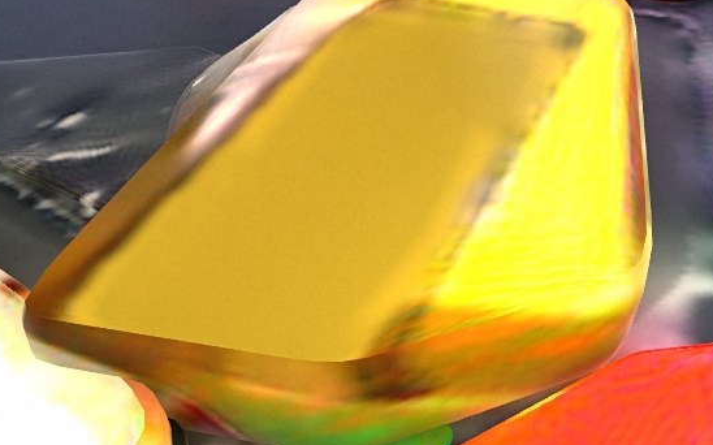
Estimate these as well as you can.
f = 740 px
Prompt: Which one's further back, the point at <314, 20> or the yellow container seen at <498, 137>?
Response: the point at <314, 20>

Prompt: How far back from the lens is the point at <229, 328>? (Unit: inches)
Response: around 6.5 inches

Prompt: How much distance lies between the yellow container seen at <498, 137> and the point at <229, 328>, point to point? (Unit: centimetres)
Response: around 9.7 centimetres

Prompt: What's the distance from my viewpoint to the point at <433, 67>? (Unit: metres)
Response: around 0.242 metres

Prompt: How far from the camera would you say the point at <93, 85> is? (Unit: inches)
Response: around 11.9 inches

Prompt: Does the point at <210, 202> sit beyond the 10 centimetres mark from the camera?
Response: yes

